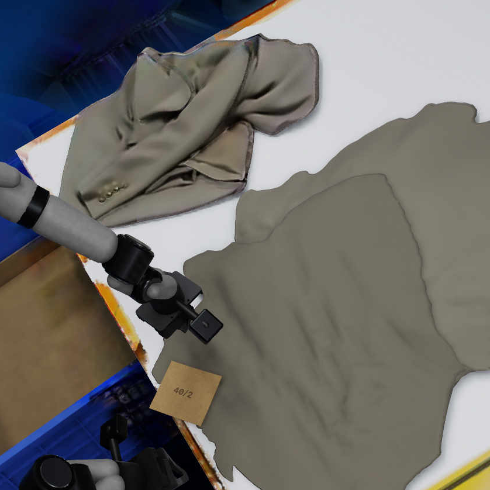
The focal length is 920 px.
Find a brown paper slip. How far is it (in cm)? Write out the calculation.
Pixel: (173, 396)
Opposite edges: (175, 418), (194, 367)
Size in the image = √((194 − 175)² + (418 − 367)²) = 54 px
Actual size ≈ 9.5 cm
Depth = focal length × actual size ÷ size in the image = 920 × 9.5 ÷ 54 = 161.9 cm
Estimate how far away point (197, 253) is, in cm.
176.1
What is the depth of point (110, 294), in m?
1.761
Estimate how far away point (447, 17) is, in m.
1.915
